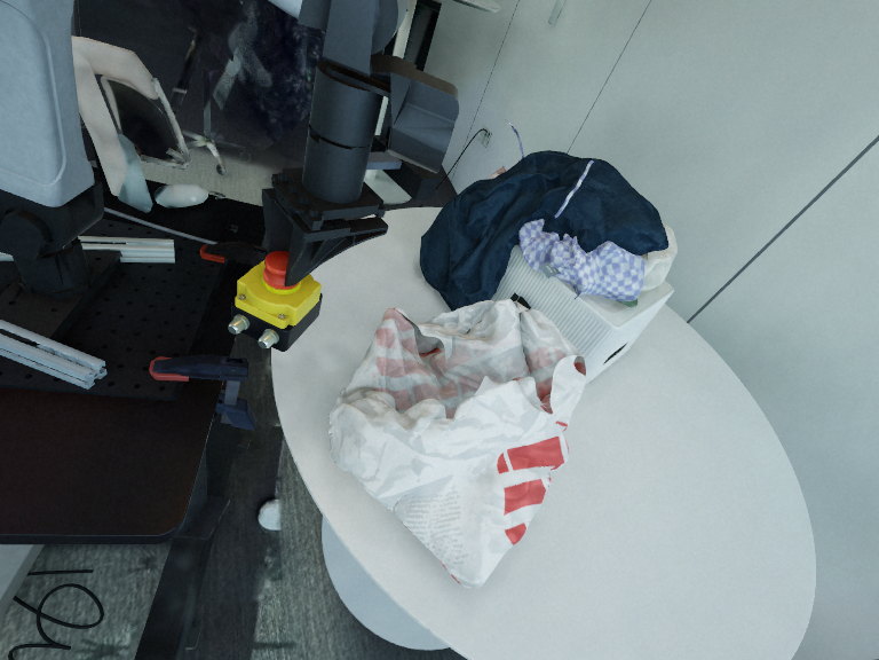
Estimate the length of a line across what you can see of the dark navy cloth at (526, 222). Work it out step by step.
Physical size ≈ 37.9 cm
Edge pixels: (420, 253), (636, 190)
Apparent size = √((636 − 420)² + (253 − 190)²) = 225 px
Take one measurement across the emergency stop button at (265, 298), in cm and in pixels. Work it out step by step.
Physical size ≈ 8.9 cm
Edge pixels: (242, 276), (302, 333)
Apparent size = √((302 − 242)² + (333 − 276)²) = 83 px
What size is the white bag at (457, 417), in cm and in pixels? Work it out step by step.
Physical size ≈ 29.7 cm
Edge pixels: (399, 518), (521, 306)
Apparent size = √((521 − 399)² + (518 − 306)²) = 245 px
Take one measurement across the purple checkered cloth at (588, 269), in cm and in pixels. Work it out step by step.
Physical size ≈ 19.4 cm
Edge pixels: (520, 246), (641, 287)
Apparent size = √((641 − 520)² + (287 − 246)²) = 128 px
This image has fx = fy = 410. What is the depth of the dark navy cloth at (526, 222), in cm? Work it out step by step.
Distance = focal length × physical size ÷ apparent size = 410 × 37.9 ÷ 225 = 69.1 cm
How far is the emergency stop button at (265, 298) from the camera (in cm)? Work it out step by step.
Distance = focal length × physical size ÷ apparent size = 410 × 8.9 ÷ 83 = 44.0 cm
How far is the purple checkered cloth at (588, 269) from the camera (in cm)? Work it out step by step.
Distance = focal length × physical size ÷ apparent size = 410 × 19.4 ÷ 128 = 62.1 cm
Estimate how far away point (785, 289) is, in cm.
117.2
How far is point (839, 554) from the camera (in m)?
1.05
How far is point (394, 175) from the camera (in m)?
0.45
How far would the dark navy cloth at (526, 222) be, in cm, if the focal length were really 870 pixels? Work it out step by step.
Distance = focal length × physical size ÷ apparent size = 870 × 37.9 ÷ 225 = 146.5 cm
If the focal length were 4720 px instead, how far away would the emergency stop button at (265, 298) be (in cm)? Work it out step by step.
Distance = focal length × physical size ÷ apparent size = 4720 × 8.9 ÷ 83 = 506.1 cm
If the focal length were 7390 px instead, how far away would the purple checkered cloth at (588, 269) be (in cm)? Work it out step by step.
Distance = focal length × physical size ÷ apparent size = 7390 × 19.4 ÷ 128 = 1120.0 cm
